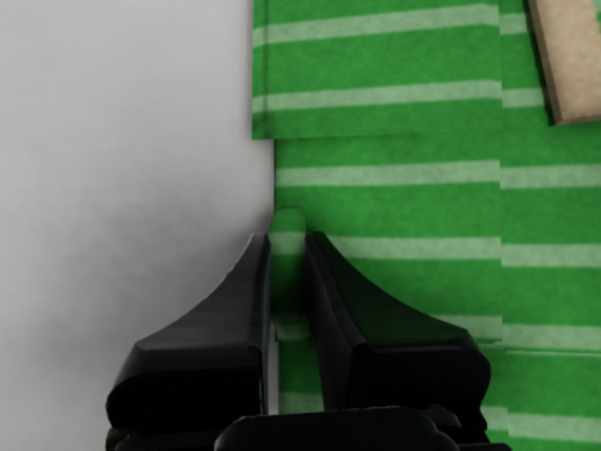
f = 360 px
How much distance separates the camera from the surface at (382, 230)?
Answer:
Roughly 126 millimeters.
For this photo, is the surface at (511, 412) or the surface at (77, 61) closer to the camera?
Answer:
The surface at (511, 412) is closer.
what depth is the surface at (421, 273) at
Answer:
123 millimeters or so.
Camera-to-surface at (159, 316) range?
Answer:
Looks like 142 millimeters.
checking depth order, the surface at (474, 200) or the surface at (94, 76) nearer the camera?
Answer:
Closer: the surface at (474, 200)
